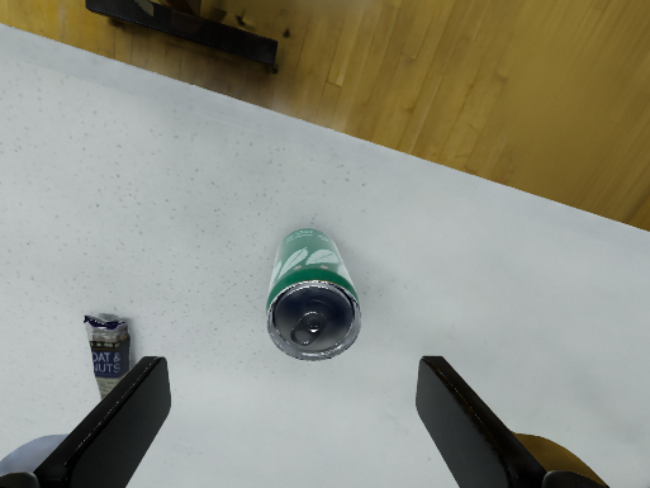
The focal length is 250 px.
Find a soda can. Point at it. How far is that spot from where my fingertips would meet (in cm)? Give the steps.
Where the fingertips would meet: at (294, 358), depth ≈ 10.0 cm
Soda can: at (331, 309), depth ≈ 14.2 cm
Ahead = object depth - fingertip depth = 14.2 - 10.0 = 4.2 cm
Right of the fingertips ≈ 2.1 cm
Down from the fingertips ≈ -0.8 cm
Distance = sqrt(ahead^2 + right^2 + down^2) = sqrt(4.2^2 + 2.1^2 + (-0.8)^2) = 4.8 cm
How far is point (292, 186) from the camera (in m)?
0.22
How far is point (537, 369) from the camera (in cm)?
28.8
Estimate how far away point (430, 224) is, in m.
0.23
